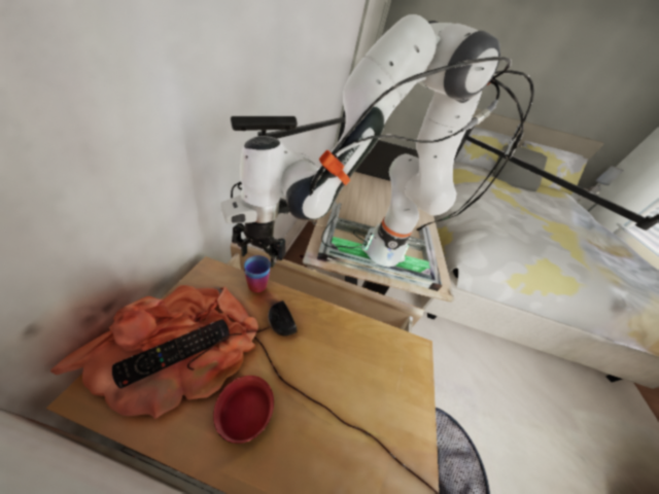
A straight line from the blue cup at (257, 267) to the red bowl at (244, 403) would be 37.0 cm long.
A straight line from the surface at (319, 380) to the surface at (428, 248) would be 75.3 cm long.
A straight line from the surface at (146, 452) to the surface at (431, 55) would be 92.4 cm long.
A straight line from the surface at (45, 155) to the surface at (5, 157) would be 4.4 cm long.
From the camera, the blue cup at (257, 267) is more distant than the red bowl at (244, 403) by 22.8 cm.
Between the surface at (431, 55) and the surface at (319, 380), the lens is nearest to the surface at (431, 55).
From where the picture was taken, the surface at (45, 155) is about 37.8 cm away.
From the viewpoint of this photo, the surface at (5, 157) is 33.9 cm away.
